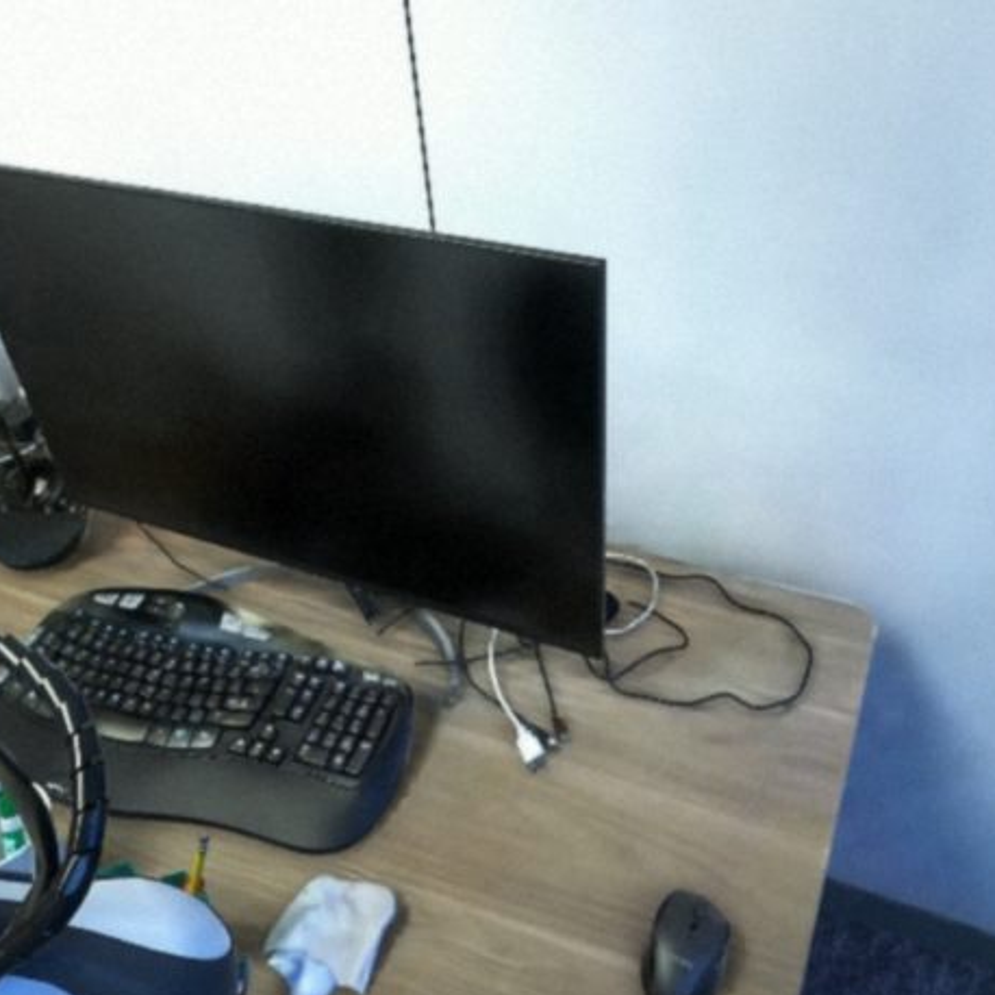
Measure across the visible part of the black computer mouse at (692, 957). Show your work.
True span ≈ 6.8 cm
Edge pixels: (645, 942), (723, 968)
Span in the image = √((723 − 645)² + (968 − 942)²) = 82 px
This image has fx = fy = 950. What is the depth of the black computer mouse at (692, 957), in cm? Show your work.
Depth = focal length × true span ÷ span in the image = 950 × 6.8 ÷ 82 = 78.8 cm
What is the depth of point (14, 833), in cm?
83.3
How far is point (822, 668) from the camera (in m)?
1.063
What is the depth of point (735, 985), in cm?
79.5
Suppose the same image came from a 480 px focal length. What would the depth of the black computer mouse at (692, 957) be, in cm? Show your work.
Depth = focal length × true span ÷ span in the image = 480 × 6.8 ÷ 82 = 39.8 cm
